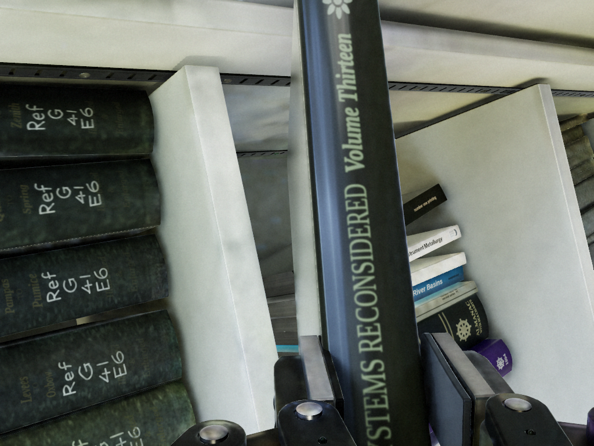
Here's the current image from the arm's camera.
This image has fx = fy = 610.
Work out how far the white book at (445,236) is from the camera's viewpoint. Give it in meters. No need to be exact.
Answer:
about 0.68 meters
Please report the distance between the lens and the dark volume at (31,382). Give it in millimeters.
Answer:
about 355 millimeters
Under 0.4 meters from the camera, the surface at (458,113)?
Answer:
no
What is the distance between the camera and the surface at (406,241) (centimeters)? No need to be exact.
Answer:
about 16 centimeters
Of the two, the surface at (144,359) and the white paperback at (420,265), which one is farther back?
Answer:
the white paperback at (420,265)
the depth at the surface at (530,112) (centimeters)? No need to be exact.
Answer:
about 62 centimeters
